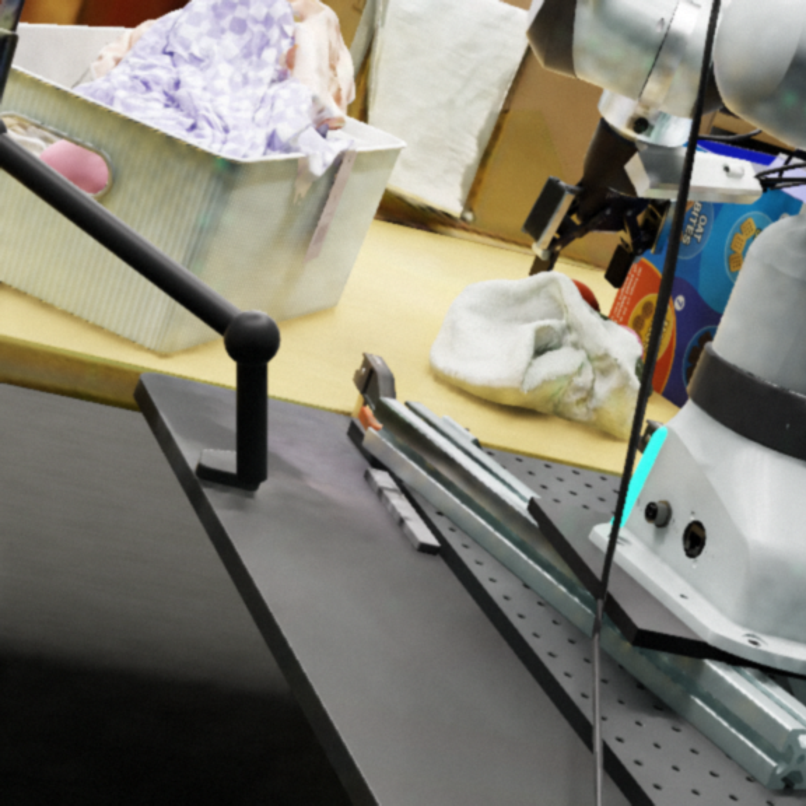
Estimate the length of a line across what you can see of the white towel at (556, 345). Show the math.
Physical size ≈ 17.1 cm
Edge pixels: (446, 314), (635, 368)
Apparent size = √((635 - 446)² + (368 - 314)²) = 197 px
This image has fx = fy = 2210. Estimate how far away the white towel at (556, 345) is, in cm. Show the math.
Distance = focal length × physical size / apparent size = 2210 × 17.1 / 197 = 191.8 cm
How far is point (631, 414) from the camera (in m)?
1.910
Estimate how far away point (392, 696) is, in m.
1.225
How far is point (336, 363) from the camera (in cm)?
183.2
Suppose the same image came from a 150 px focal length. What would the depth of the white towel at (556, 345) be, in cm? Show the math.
Distance = focal length × physical size / apparent size = 150 × 17.1 / 197 = 13.0 cm
